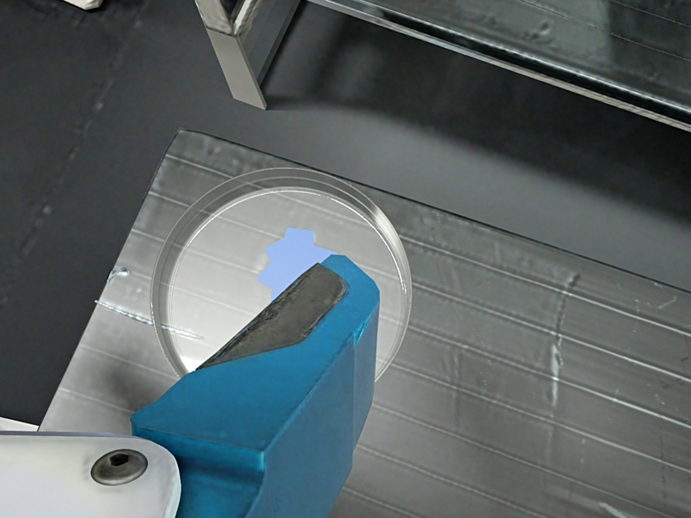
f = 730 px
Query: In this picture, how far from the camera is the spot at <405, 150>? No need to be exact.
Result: 18 in, roughly.
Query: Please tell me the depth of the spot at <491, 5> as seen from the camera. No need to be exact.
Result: The depth is 12 in.
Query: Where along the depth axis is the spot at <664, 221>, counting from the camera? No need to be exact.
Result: Somewhere near 17 in.
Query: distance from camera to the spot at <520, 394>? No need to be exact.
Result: Maybe 10 in.
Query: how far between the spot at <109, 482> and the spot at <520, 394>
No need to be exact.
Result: approx 7 in
